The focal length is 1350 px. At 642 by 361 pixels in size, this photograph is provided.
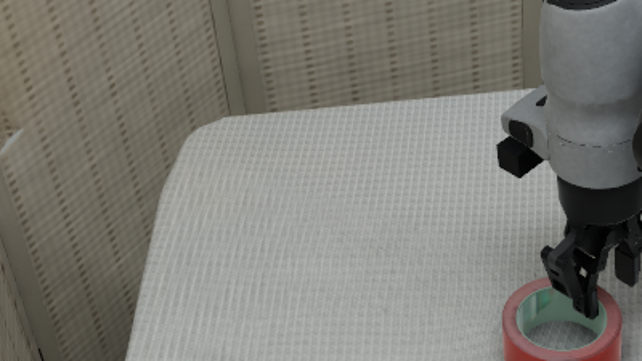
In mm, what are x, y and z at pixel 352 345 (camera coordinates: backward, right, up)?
(-1280, 29, -156)

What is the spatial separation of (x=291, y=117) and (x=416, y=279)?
31.0 centimetres

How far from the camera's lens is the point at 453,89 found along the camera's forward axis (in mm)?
2248

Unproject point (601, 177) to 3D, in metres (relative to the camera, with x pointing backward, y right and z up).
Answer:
(-1.094, 0.226, 0.003)

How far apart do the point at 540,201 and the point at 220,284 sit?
341mm

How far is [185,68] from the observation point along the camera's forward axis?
6.672ft

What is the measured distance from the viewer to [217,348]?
4.256 feet

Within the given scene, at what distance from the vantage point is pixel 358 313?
4.301 ft

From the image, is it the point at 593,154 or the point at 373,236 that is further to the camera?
the point at 373,236

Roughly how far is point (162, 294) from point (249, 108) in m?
0.855

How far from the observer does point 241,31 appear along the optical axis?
6.868 feet

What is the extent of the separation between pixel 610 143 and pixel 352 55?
3.686 ft

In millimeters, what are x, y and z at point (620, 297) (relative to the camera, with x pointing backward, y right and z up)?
(-1287, 283, -111)

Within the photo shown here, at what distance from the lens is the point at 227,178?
149.1 cm

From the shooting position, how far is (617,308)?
121.6cm

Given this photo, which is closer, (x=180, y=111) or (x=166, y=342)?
(x=166, y=342)

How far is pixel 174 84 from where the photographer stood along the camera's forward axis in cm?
202.4

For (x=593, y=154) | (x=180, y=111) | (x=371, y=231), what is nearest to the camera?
(x=593, y=154)

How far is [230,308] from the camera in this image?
1336 mm

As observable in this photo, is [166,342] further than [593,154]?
Yes

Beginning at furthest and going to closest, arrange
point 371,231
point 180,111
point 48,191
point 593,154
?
point 180,111, point 48,191, point 371,231, point 593,154

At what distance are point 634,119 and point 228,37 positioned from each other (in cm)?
110.6

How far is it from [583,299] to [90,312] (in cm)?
102.0
